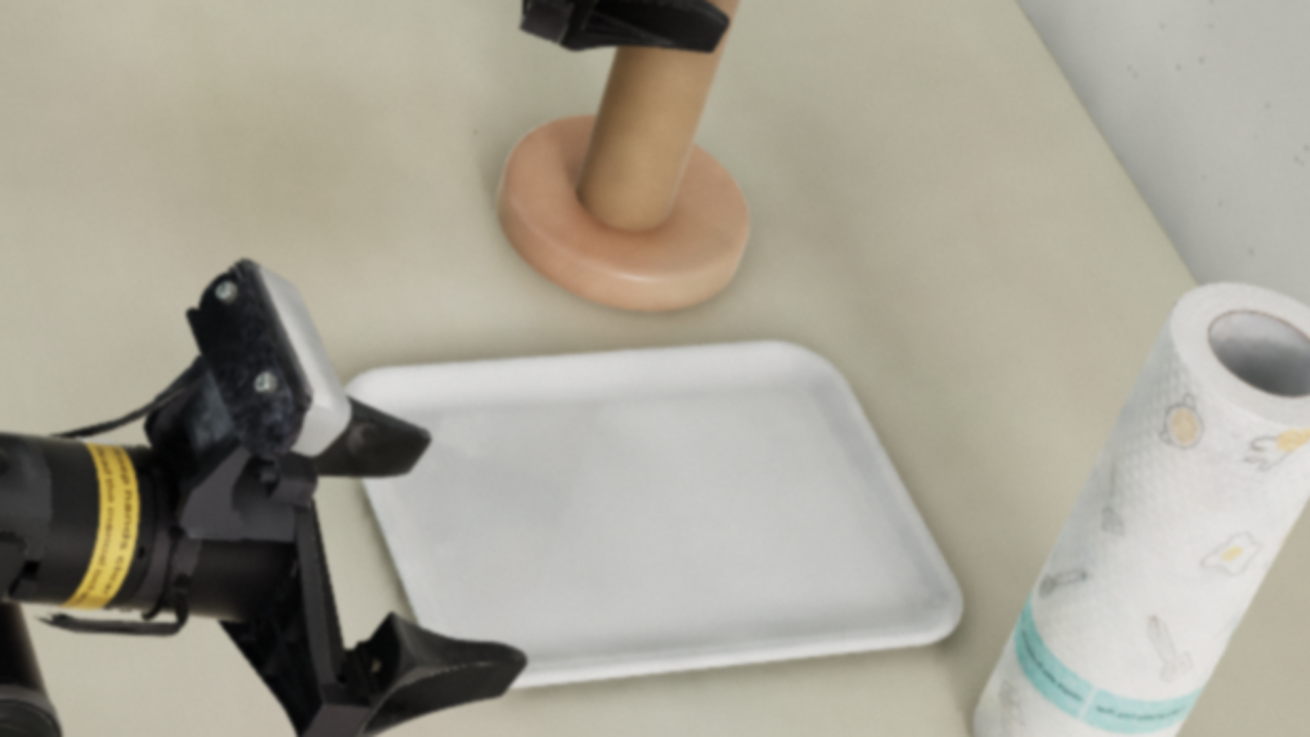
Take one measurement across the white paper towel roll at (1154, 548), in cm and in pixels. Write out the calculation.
Actual size: about 8.0 cm
Endpoints: (1073, 507), (1252, 597)
Size in the image = sqrt((1252 - 1073)^2 + (597 - 507)^2) = 200 px
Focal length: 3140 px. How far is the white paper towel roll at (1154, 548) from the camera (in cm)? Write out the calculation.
Distance = focal length * actual size / size in the image = 3140 * 8.0 / 200 = 125.6 cm
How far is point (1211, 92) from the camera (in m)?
1.650
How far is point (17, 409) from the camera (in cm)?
142.7
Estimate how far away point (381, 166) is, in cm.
160.8
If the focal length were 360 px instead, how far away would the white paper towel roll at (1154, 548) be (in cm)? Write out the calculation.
Distance = focal length * actual size / size in the image = 360 * 8.0 / 200 = 14.4 cm
